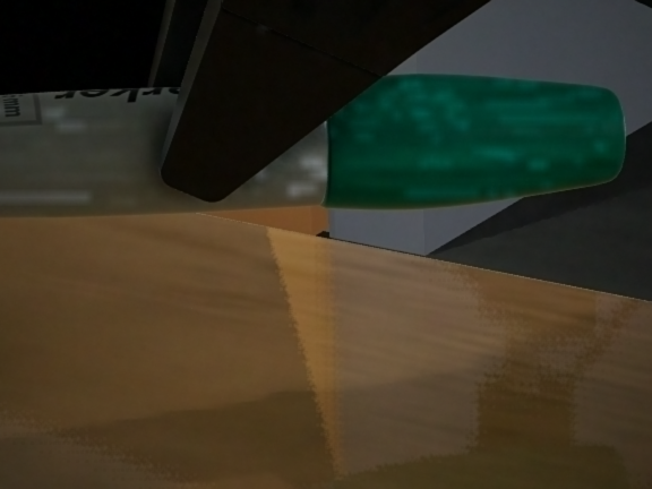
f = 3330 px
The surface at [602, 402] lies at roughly 0.532 meters from the camera.
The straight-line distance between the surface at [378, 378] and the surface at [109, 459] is 0.050 meters.
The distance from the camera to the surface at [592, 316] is 0.566 meters.
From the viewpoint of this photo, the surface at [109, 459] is 0.521 meters away.
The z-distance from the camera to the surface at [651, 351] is 0.550 meters.
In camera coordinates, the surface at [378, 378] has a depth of 0.545 meters.
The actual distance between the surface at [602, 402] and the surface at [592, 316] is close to 0.036 meters.
